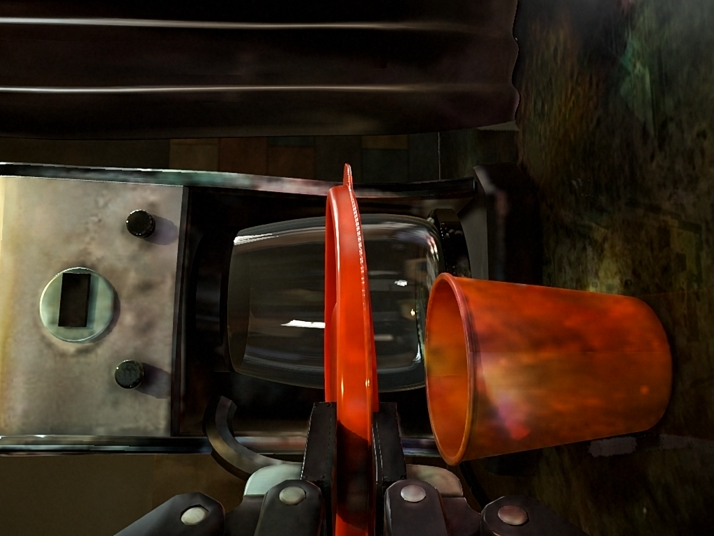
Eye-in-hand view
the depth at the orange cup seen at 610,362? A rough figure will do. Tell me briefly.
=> Depth: 21 cm.
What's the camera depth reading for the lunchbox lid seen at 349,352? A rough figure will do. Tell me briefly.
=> Approximately 15 cm.
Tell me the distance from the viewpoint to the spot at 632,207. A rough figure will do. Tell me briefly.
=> Approximately 25 cm.
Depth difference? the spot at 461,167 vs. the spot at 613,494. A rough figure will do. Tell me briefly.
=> Something like 27 cm.
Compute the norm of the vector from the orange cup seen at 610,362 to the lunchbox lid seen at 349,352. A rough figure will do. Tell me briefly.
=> ~11 cm
